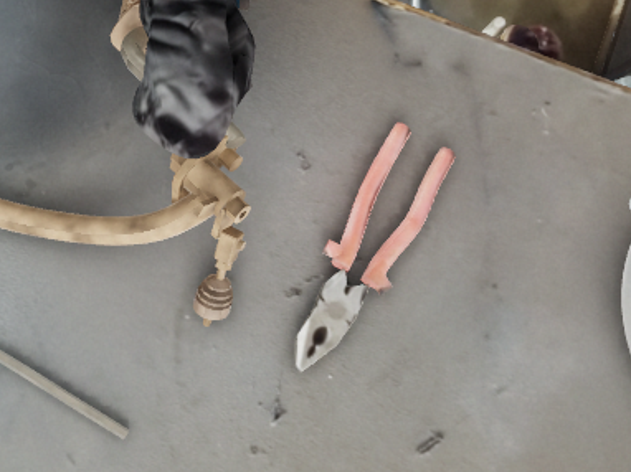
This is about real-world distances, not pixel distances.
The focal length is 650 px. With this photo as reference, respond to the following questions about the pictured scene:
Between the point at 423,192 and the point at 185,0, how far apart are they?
0.861 ft

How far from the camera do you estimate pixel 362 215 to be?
1.635 ft

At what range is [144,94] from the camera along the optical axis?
0.334m

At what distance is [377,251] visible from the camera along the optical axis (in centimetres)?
50.1

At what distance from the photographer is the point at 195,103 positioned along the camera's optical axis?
314 millimetres

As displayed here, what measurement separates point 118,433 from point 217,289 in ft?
0.384

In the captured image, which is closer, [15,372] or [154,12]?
[154,12]

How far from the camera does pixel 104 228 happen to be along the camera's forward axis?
1.441 ft

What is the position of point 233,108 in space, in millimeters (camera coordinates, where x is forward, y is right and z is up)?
(313, -40, 62)

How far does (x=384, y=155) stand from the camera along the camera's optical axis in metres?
0.514

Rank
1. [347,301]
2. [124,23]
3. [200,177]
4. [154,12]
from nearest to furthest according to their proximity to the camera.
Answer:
[154,12] < [200,177] < [124,23] < [347,301]

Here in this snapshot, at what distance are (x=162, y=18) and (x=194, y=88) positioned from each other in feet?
0.128

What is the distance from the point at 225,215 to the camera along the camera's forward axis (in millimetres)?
418

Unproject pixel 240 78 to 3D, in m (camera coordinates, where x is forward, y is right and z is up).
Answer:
(0.314, -0.037, 0.077)

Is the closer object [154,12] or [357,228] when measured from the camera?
[154,12]

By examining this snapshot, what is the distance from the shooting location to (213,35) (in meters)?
0.308

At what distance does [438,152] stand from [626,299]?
182 mm
